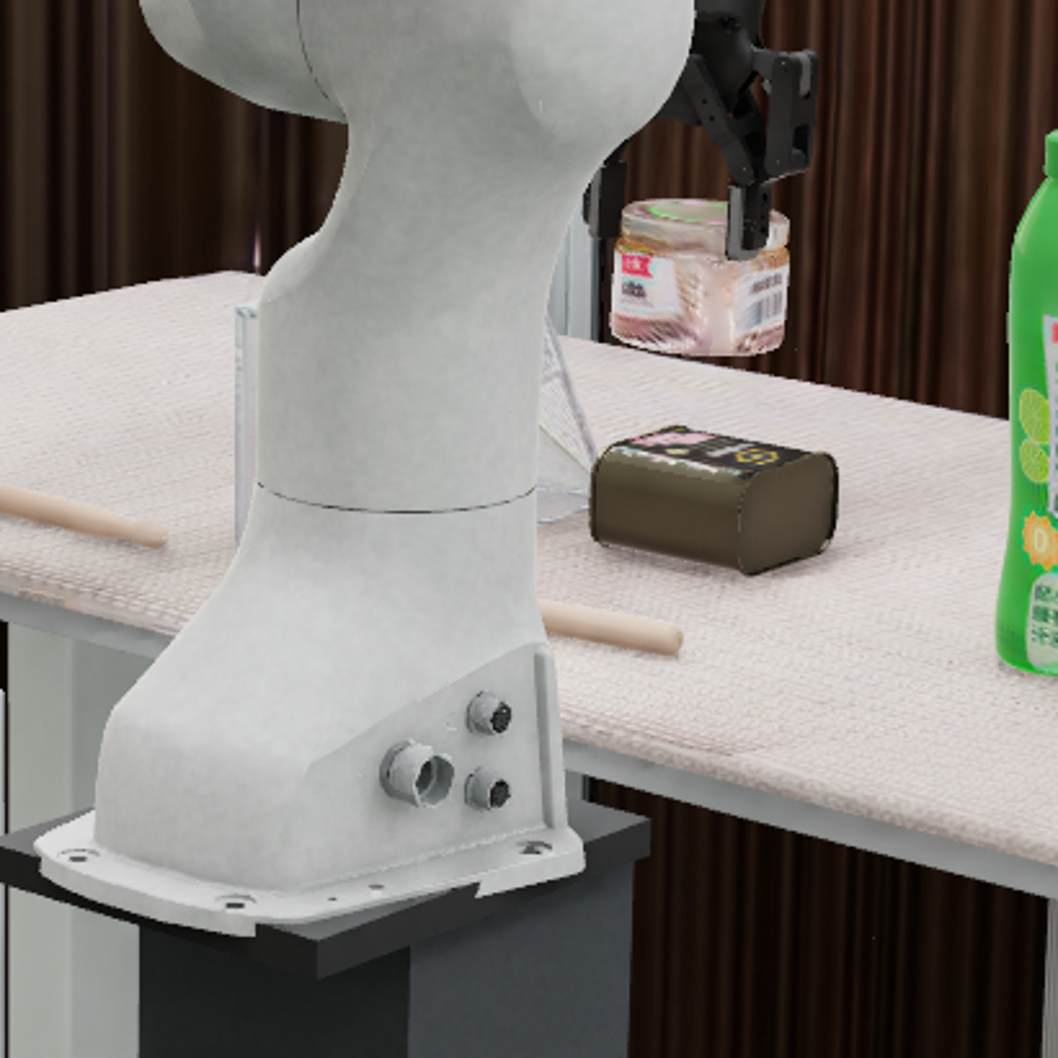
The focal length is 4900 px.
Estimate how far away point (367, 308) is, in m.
1.84
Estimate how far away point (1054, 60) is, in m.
2.67
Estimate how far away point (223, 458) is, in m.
2.58
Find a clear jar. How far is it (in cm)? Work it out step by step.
Location: (669, 318)
Opposite edges: (611, 291), (786, 305)
Apparent span = √((786 − 611)² + (305 − 291)²) = 176 px
Real span ≈ 8.7 cm
Distance from the camera = focal length × real span / apparent span = 4900 × 8.7 / 176 = 242.2 cm
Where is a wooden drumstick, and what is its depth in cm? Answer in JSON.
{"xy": [19, 504], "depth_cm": 244.2}
